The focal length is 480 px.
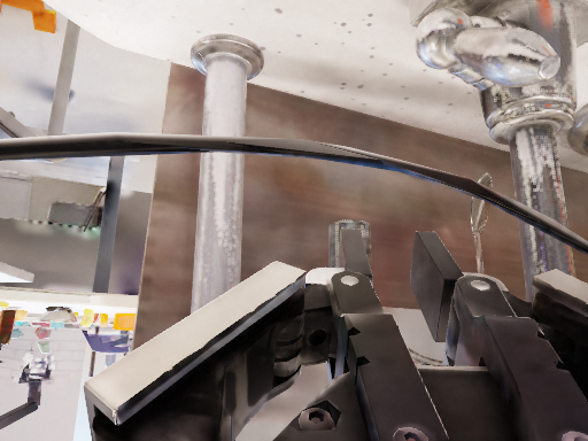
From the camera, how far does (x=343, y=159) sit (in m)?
0.068

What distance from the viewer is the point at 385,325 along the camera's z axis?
9.7 centimetres

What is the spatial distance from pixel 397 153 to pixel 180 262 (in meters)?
0.185

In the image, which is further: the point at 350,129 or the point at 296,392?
the point at 350,129

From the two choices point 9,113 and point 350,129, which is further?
point 9,113

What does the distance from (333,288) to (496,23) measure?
15.2cm

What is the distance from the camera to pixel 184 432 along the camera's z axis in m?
0.078

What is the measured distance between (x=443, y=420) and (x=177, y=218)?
8.56 inches

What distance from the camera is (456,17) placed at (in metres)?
0.195

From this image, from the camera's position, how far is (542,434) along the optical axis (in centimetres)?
7.2

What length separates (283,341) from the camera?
0.120m

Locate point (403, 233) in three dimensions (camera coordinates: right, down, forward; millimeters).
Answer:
(79, 10, 344)

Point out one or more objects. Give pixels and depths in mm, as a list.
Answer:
- hanging utensil (477, 224): 304 mm
- tap lever (443, 33): 195 mm

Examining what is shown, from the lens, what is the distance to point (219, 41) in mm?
270

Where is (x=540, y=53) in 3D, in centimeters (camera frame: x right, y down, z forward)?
(7.9, -5.4, 15.3)

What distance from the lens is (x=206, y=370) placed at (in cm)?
9.3

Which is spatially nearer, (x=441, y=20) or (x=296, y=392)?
(x=441, y=20)

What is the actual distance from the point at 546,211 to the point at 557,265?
2.3 centimetres
